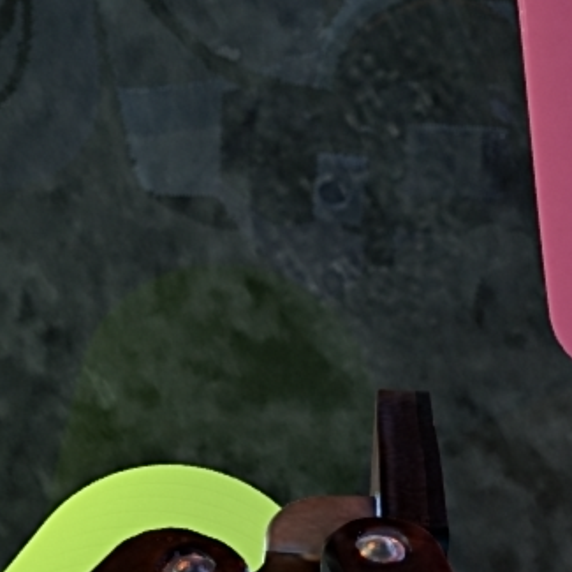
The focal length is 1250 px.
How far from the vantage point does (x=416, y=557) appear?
0.121 metres

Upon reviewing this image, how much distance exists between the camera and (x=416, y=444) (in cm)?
14.8

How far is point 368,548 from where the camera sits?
4.79 inches

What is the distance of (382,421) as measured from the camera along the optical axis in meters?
0.154

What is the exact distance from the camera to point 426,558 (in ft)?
0.395

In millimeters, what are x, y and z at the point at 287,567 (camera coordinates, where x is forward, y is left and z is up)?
(128, 0, -28)

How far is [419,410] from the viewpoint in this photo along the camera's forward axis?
15.7cm

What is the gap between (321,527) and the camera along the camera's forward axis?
0.445 ft

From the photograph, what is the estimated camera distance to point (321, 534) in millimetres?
134
